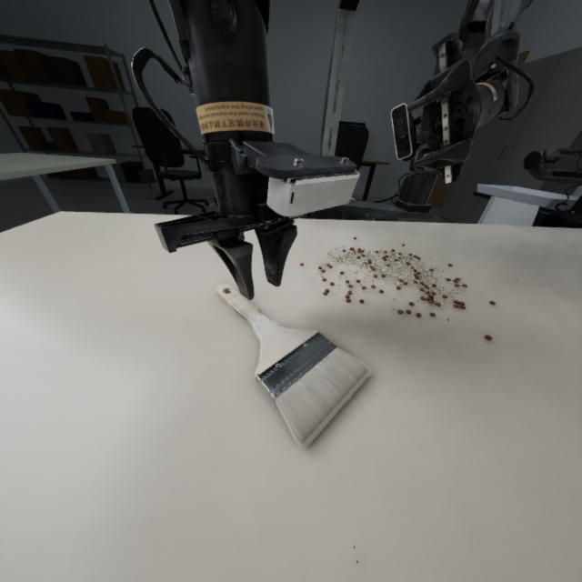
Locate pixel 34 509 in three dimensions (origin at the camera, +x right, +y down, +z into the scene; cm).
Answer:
(-16.3, 13.8, 12.9)

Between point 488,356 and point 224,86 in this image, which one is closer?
point 224,86

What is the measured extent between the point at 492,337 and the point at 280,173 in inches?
13.61

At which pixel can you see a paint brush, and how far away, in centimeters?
[306, 366], 20.9 centimeters

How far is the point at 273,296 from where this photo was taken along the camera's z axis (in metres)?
0.317

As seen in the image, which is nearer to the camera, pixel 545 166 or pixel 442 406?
pixel 442 406

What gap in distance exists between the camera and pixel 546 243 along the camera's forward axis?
23.30 inches

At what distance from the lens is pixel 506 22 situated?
0.334m

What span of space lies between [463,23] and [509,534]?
2.578 feet

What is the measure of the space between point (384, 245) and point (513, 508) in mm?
457

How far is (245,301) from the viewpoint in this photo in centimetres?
28.6

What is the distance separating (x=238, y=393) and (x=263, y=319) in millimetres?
90

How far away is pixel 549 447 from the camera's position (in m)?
0.175

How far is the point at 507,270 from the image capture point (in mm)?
437

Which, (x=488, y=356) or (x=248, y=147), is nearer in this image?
(x=248, y=147)

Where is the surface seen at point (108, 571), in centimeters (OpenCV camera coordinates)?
(-10.1, 15.5, 11.3)

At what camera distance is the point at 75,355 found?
21.6 centimetres

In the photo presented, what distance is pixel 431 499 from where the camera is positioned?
14.4 cm
